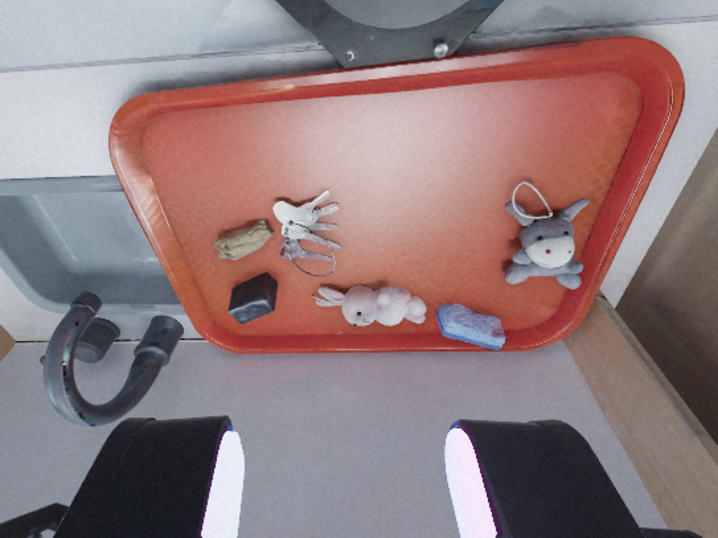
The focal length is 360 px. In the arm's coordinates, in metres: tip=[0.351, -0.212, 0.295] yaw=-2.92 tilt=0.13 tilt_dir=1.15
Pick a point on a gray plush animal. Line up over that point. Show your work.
Gray plush animal: pixel (558, 246)
Spot straight below the gripper: (350, 140)
Error right in the image ≈ 0.165 m
Error up in the image ≈ -0.065 m
Image right, in the arm's axes = (cos(yaw), sin(yaw)) = (cos(-2.92), sin(-2.92)) = (-0.976, -0.220)
Image up, in the arm's axes = (-sin(yaw), cos(yaw)) = (0.220, -0.976)
Move = error right × image right + error up × image up = 0.165 × (-0.976, -0.220) + (-0.065) × (0.220, -0.976) = (-0.175, 0.027) m
Goal = tip + move = (0.351, -0.212) + (-0.175, 0.027) = (0.176, -0.185) m
Distance to move = √((-0.175)² + 0.027²) = 0.177 m
Already lined up (within 0.02 m)? 0.177 ≥ 0.02, so no
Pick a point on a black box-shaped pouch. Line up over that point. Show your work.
Black box-shaped pouch: pixel (263, 299)
Spot straight below the gripper: (350, 140)
Error right in the image ≈ -0.074 m
Error up in the image ≈ -0.142 m
Image right, in the arm's axes = (cos(yaw), sin(yaw)) = (cos(-2.92), sin(-2.92)) = (-0.976, -0.220)
Image up, in the arm's axes = (-sin(yaw), cos(yaw)) = (0.220, -0.976)
Move = error right × image right + error up × image up = -0.074 × (-0.976, -0.220) + (-0.142) × (0.220, -0.976) = (0.041, 0.155) m
Goal = tip + move = (0.351, -0.212) + (0.041, 0.155) = (0.392, -0.057) m
Distance to move = √(0.041² + 0.155²) = 0.160 m
Already lined up (within 0.02 m)? 0.160 ≥ 0.02, so no
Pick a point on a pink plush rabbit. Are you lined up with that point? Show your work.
Pink plush rabbit: pixel (385, 304)
Spot straight below the gripper: (350, 140)
Error right in the image ≈ 0.042 m
Error up in the image ≈ -0.154 m
Image right, in the arm's axes = (cos(yaw), sin(yaw)) = (cos(-2.92), sin(-2.92)) = (-0.976, -0.220)
Image up, in the arm's axes = (-sin(yaw), cos(yaw)) = (0.220, -0.976)
Move = error right × image right + error up × image up = 0.042 × (-0.976, -0.220) + (-0.154) × (0.220, -0.976) = (-0.075, 0.141) m
Goal = tip + move = (0.351, -0.212) + (-0.075, 0.141) = (0.276, -0.071) m
Distance to move = √((-0.075)² + 0.141²) = 0.160 m
Lined up (within 0.02 m)? 0.160 ≥ 0.02, so no
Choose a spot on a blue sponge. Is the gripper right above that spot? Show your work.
Blue sponge: pixel (484, 327)
Spot straight below the gripper: (350, 140)
Error right in the image ≈ 0.145 m
Error up in the image ≈ -0.180 m
Image right, in the arm's axes = (cos(yaw), sin(yaw)) = (cos(-2.92), sin(-2.92)) = (-0.976, -0.220)
Image up, in the arm's axes = (-sin(yaw), cos(yaw)) = (0.220, -0.976)
Move = error right × image right + error up × image up = 0.145 × (-0.976, -0.220) + (-0.180) × (0.220, -0.976) = (-0.181, 0.144) m
Goal = tip + move = (0.351, -0.212) + (-0.181, 0.144) = (0.170, -0.068) m
Distance to move = √((-0.181)² + 0.144²) = 0.231 m
Lined up (within 0.02 m)? 0.231 ≥ 0.02, so no
